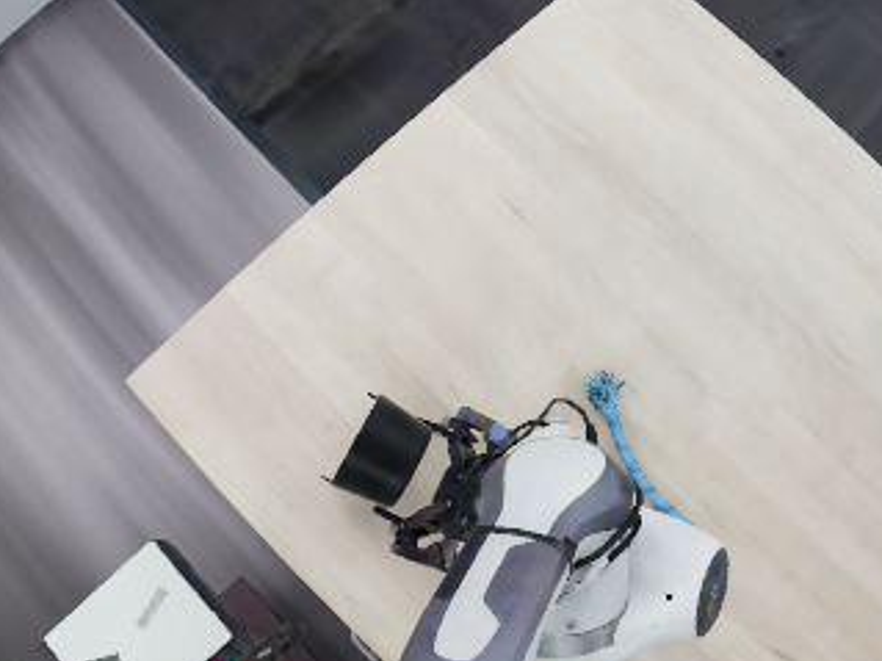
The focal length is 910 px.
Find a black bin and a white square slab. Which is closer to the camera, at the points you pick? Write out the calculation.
Black bin: pixel (374, 449), depth ≈ 76.0 cm
White square slab: pixel (134, 651), depth ≈ 94.6 cm
Comparison: 76.0 < 94.6
Closer: black bin
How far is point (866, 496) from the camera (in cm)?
94.7
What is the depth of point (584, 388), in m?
0.960
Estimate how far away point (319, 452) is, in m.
0.918
